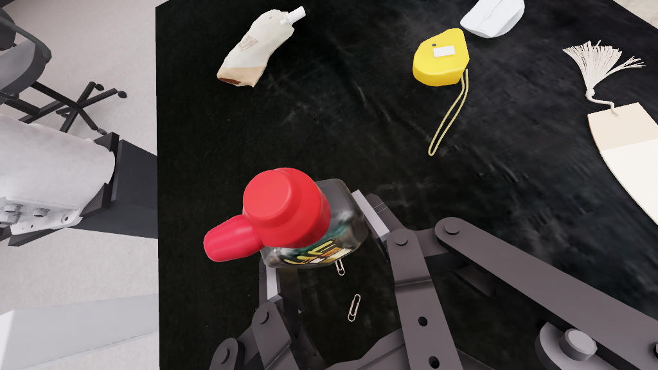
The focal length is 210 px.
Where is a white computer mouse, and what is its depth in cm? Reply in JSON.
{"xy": [478, 23], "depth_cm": 31.3}
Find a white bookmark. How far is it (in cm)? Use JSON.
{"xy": [634, 140], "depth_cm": 23.2}
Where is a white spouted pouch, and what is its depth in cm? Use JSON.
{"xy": [266, 28], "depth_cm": 43.0}
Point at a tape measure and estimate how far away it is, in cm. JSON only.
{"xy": [448, 69], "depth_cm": 28.6}
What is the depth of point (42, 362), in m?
0.32
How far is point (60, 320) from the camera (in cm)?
35.0
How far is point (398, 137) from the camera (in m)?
0.30
